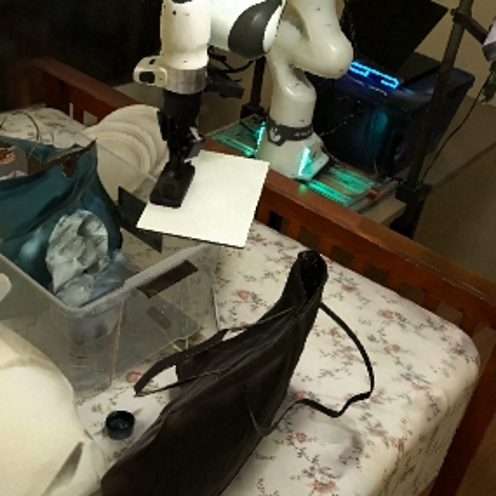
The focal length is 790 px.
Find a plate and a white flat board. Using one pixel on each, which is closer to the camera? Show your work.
Plate: at (122, 129), depth ≈ 213.8 cm
White flat board: at (227, 195), depth ≈ 155.1 cm
Comparison: 155.1 < 213.8
Answer: white flat board
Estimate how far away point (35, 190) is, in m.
1.51
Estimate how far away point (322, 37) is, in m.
1.85
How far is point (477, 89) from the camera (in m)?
3.12
